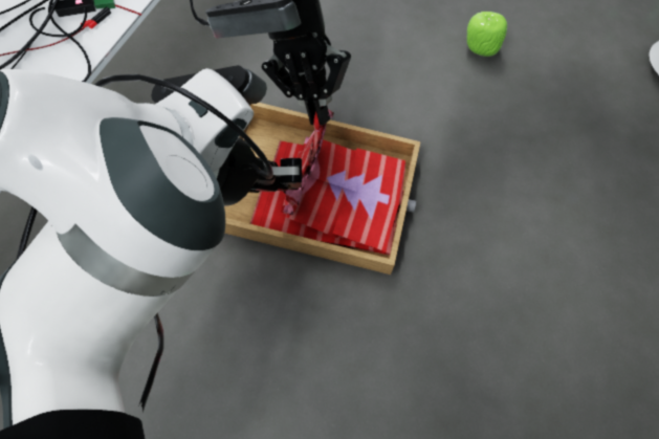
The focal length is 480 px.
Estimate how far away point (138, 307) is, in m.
0.317
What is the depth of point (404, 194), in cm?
71.8
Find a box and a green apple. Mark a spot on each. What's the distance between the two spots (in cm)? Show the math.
Box: at (400, 147), depth ≈ 78.0 cm
Green apple: at (484, 42), depth ≈ 88.8 cm
Offset across the image ≈ 25.4 cm
Depth offset = 88.8 − 78.0 = 10.8 cm
Total distance = √(offset across the image² + depth offset²) = √(25.4² + 10.8²) = 27.6 cm
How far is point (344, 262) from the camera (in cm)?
69.3
